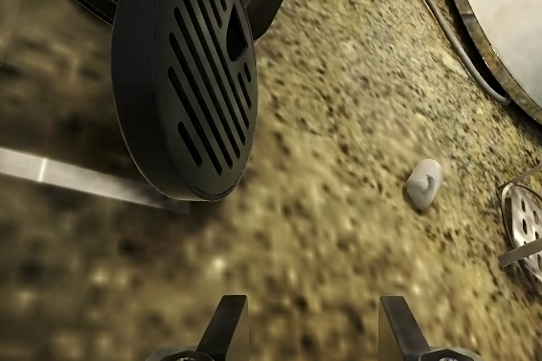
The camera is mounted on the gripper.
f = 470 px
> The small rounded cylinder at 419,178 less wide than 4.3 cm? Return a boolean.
true
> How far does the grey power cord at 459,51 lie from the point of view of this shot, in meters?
About 0.481 m from the camera.
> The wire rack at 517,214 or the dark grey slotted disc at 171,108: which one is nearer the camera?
It's the dark grey slotted disc.
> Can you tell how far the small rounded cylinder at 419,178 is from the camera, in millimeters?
The camera is 288 mm from the small rounded cylinder at 419,178.
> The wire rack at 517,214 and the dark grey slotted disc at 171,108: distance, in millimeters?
Estimated: 294 mm.
